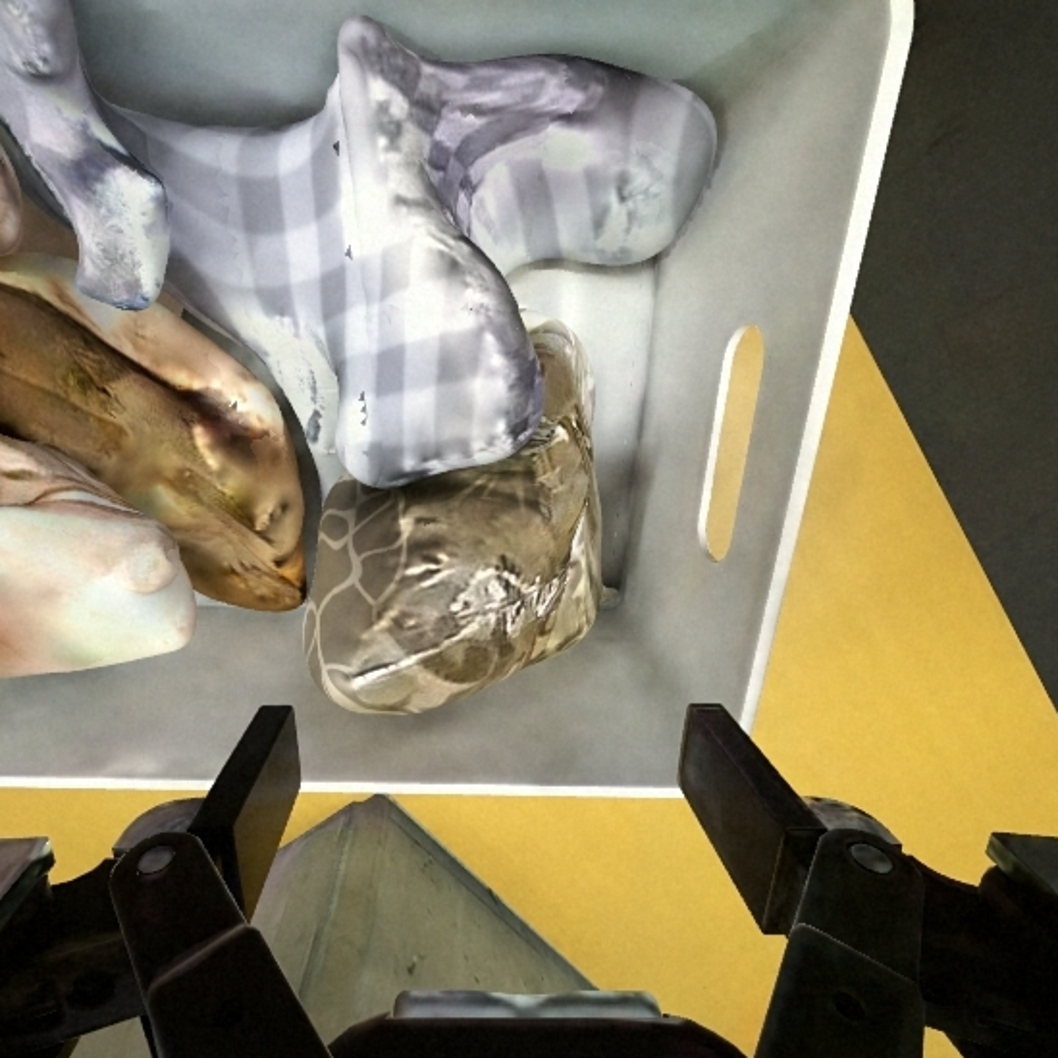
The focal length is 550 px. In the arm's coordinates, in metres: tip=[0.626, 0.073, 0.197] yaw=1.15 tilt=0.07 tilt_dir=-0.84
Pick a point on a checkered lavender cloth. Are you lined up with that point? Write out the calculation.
Checkered lavender cloth: pixel (423, 353)
Going straight down, the gripper lands at: (480, 553)
Gap right in the image ≈ -0.024 m
Gap up in the image ≈ 0.079 m
Image right, in the arm's axes = (cos(yaw), sin(yaw)) = (cos(1.15), sin(1.15)) = (0.408, 0.913)
Image up, in the arm's axes = (-sin(yaw), cos(yaw)) = (-0.913, 0.408)
Move = gap right · image right + gap up · image up = -0.024 · (0.408, 0.913) + 0.079 · (-0.913, 0.408) = (-0.082, 0.010) m
Target = tip + move = (0.626, 0.073) + (-0.082, 0.010) = (0.544, 0.083) m
Distance to move = √((-0.082)² + 0.010²) = 0.083 m
Lined up (within 0.02 m)? 0.083 ≥ 0.02, so no
